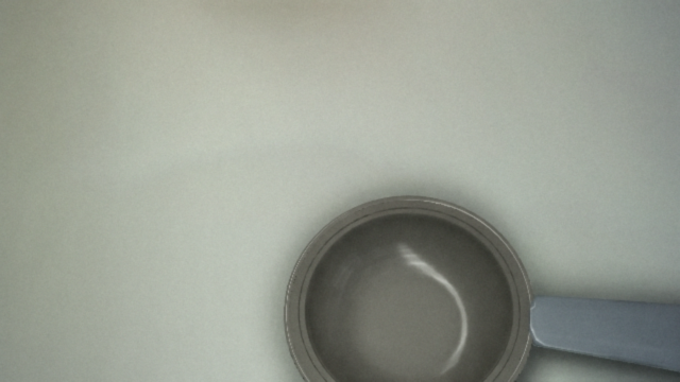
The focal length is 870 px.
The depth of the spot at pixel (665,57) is 250 mm.
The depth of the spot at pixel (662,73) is 247 mm.
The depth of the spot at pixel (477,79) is 253 mm.
